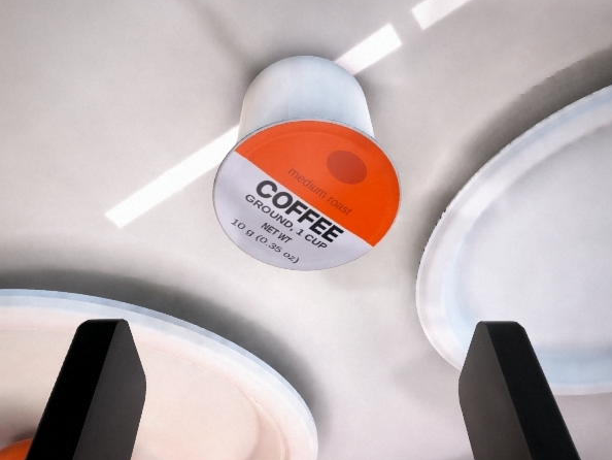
The distance between the lens and the spot at (341, 250) is 13.7 centimeters.
Looking through the camera, the spot at (260, 453) is about 28.0 centimeters away.
The z-distance from the camera to the plate at (47, 294) is 18.7 centimeters.
